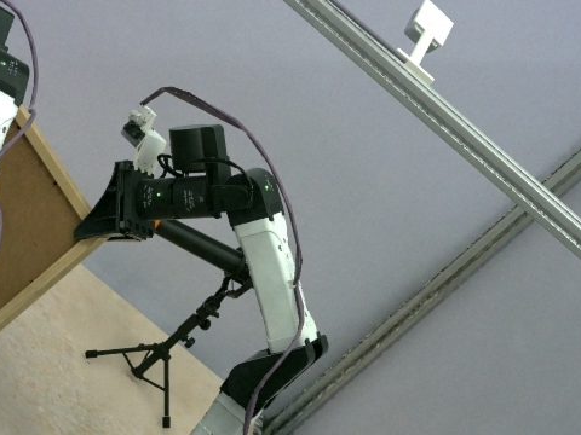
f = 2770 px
Prompt: How far is the black microphone at x=214, y=255 located from the black tripod stand at x=211, y=305? No need to be exact.
Response: 0.1 m

Prompt: Determine the distance from the point at x=462, y=6 to the point at x=116, y=206. No need to be exact.
Response: 0.8 m

Prompt: What's the distance to the point at x=0, y=422 from the camera position? No need to be exact.
Response: 3.9 m

Prompt: Tell me how far into the scene the black tripod stand at x=211, y=305 sits, measured from the camera. No need to be exact.
Response: 4.2 m

Prompt: How far is the black microphone at x=214, y=255 from where the picture was taken? No need to be exact.
Response: 4.2 m

Prompt: Checking: how far is the point at x=462, y=6 from my camera right now? No need to be exact.
Response: 4.3 m

Prompt: From the point at x=248, y=402, how far is the point at x=219, y=191? No need to be exact.
Response: 0.3 m

Prompt: From the camera, how far is the point at x=248, y=402? No need to be exact.
Response: 3.7 m

